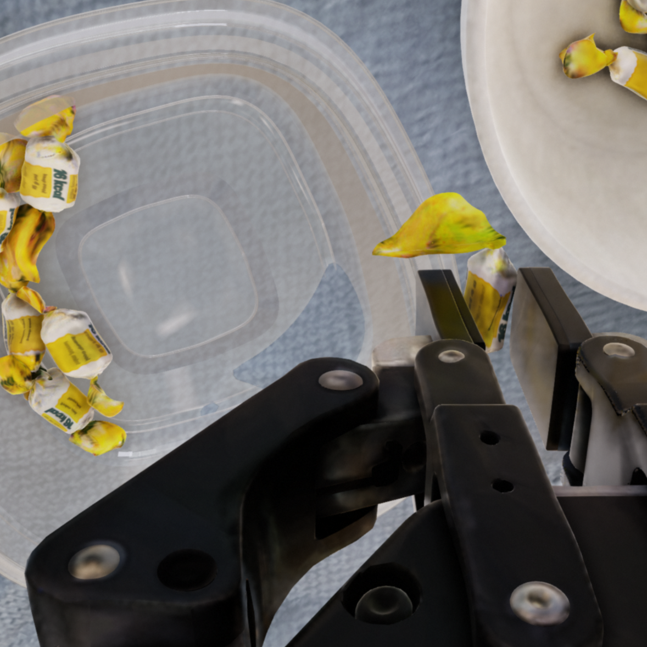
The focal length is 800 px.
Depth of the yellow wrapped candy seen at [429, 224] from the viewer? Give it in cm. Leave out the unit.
15.8
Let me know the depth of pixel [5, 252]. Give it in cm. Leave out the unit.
26.6
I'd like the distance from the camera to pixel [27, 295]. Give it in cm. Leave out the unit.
26.5
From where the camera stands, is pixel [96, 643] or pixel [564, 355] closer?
pixel [96, 643]
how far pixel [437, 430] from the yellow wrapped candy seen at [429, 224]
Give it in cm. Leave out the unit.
6.7
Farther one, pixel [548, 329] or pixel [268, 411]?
pixel [548, 329]
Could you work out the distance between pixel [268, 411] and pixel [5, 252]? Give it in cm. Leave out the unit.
18.4
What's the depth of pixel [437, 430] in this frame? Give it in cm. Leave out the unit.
10.0
